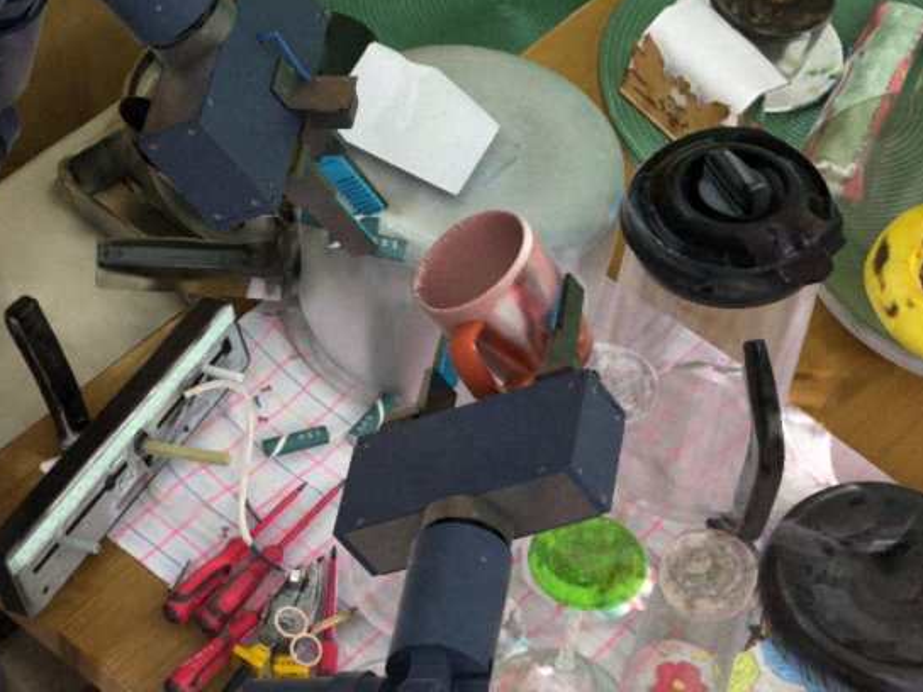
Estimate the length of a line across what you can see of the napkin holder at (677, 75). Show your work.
Real span ≈ 10.3 cm
Opposite edges: (655, 131), (743, 35)
Span in pixels = sqrt((743 - 655)^2 + (131 - 35)^2) = 130 px
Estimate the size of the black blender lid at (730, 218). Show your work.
Real span ≈ 14.1 cm
Opposite edges: (638, 261), (824, 176)
Span in pixels = sqrt((824 - 638)^2 + (261 - 176)^2) = 205 px
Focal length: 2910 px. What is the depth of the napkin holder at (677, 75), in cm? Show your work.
Distance = focal length * real span / span in pixels = 2910 * 10.3 / 130 = 230.6 cm
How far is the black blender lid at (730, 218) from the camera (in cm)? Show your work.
Distance = focal length * real span / span in pixels = 2910 * 14.1 / 205 = 200.2 cm
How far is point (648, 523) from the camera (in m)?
2.05
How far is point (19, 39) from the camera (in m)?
1.60
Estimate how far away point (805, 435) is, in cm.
212.1
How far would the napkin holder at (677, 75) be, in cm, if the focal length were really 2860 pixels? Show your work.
Distance = focal length * real span / span in pixels = 2860 * 10.3 / 130 = 226.6 cm
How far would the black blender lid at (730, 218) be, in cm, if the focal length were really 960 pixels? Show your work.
Distance = focal length * real span / span in pixels = 960 * 14.1 / 205 = 66.0 cm
